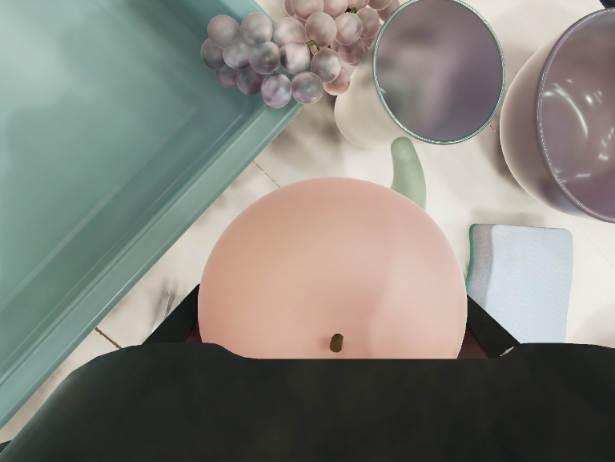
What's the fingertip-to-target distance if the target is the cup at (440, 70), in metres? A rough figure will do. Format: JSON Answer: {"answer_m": 0.20}
